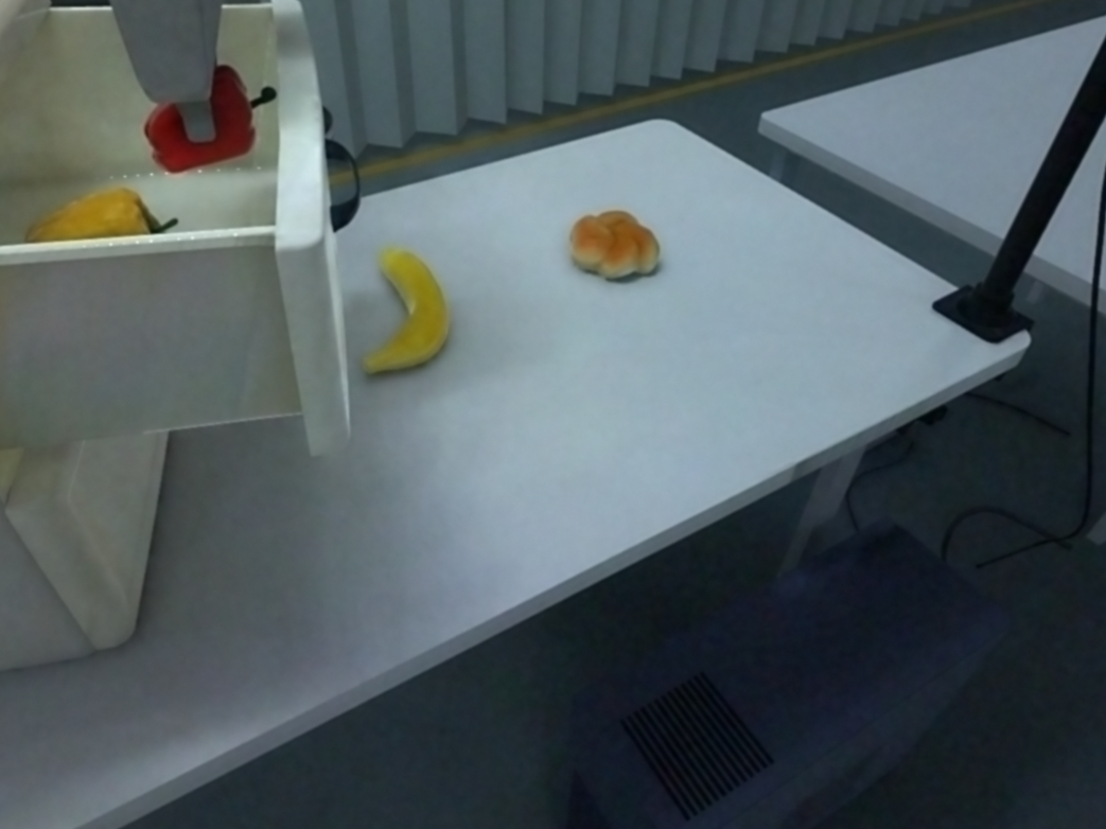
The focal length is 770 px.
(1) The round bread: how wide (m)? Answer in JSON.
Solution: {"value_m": 0.095}
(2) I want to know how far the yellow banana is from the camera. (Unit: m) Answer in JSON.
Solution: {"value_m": 0.746}
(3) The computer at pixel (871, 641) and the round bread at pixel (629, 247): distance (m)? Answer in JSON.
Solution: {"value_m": 0.527}
